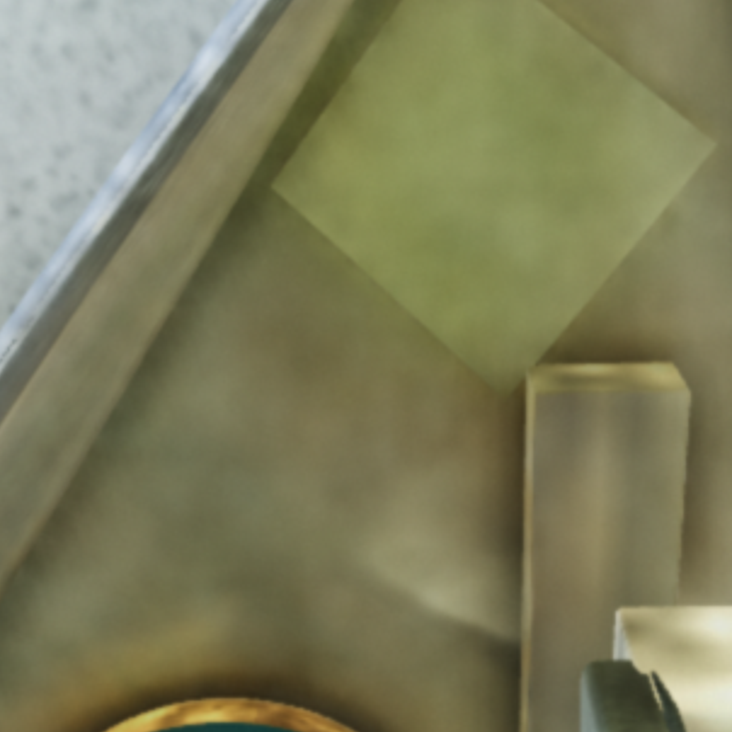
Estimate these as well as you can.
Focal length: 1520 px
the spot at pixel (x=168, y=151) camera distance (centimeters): 13.2
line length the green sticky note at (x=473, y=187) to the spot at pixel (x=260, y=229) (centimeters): 3.4
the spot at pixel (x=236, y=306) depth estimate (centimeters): 24.7
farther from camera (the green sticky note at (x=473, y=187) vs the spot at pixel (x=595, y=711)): green sticky note at (x=473, y=187)
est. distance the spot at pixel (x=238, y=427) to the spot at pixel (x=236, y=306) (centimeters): 2.1
